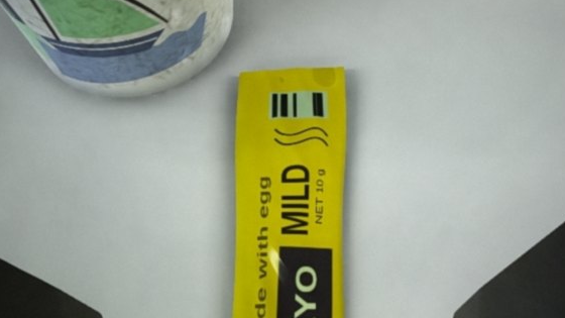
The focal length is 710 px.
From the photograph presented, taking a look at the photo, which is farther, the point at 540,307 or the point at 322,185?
the point at 322,185

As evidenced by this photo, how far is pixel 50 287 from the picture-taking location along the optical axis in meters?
0.083

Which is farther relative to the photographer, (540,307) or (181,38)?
(181,38)

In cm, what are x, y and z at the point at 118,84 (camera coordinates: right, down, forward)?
(-4.5, -2.0, 19.9)

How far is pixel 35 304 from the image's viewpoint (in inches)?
3.13

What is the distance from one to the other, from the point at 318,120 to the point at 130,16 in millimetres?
54

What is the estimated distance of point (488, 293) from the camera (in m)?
0.079

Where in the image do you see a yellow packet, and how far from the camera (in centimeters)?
[291, 216], 17.5 centimeters

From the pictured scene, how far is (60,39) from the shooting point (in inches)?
7.15

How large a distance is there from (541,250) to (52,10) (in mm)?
138

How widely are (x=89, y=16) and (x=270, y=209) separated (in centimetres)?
6.3

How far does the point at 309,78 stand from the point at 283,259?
5.5cm

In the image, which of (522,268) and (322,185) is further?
(322,185)

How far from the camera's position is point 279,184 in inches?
7.06

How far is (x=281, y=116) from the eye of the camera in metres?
0.191

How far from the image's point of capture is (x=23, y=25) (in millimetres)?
185

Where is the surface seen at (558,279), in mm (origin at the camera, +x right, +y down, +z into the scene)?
(23, 10, 59)

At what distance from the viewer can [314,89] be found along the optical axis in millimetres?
197
